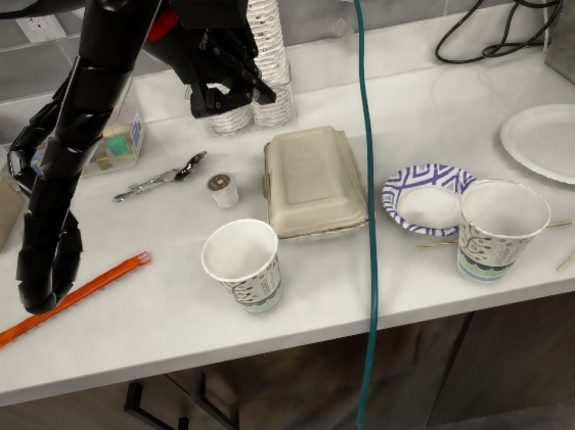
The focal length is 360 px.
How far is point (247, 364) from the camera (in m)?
0.547
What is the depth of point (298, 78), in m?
0.840
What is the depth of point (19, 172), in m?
0.195
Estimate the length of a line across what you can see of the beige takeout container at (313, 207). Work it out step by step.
Actual size ≈ 15.8 cm
Edge pixels: (262, 193), (362, 176)
Size in pixels = √((362 - 262)² + (193 - 176)²) = 101 px
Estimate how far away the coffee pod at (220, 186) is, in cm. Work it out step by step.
Actual size ≈ 6.0 cm
Edge pixels: (218, 173), (224, 208)
Size in pixels = √((224 - 218)² + (208 - 173)²) = 36 px
Depth = focal length × actual size / size in pixels = 360 × 6.0 / 36 = 60.0 cm
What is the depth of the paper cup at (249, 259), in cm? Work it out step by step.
Actual size ≈ 12.0 cm
Edge pixels: (219, 228), (283, 294)
Size in pixels = √((283 - 219)² + (294 - 228)²) = 92 px
Depth = focal length × actual size / size in pixels = 360 × 12.0 / 92 = 47.0 cm
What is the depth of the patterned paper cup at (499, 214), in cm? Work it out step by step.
Actual size ≈ 12.5 cm
Edge pixels: (457, 264), (524, 186)
Size in pixels = √((524 - 457)² + (264 - 186)²) = 103 px
Depth = focal length × actual size / size in pixels = 360 × 12.5 / 103 = 43.7 cm
